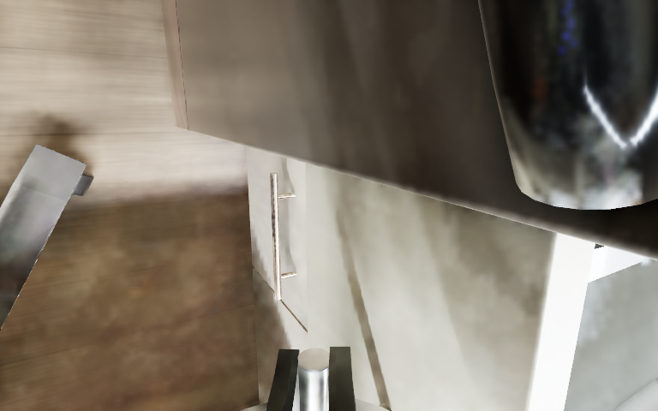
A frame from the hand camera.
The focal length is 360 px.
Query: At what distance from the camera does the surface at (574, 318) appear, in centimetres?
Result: 8.9 cm
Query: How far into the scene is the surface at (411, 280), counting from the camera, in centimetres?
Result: 12.0 cm
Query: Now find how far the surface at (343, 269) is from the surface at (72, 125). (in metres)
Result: 0.762 m
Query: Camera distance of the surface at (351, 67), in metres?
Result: 0.130 m
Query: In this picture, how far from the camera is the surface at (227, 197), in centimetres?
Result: 87.1 cm
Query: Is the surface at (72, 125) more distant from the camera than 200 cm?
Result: no
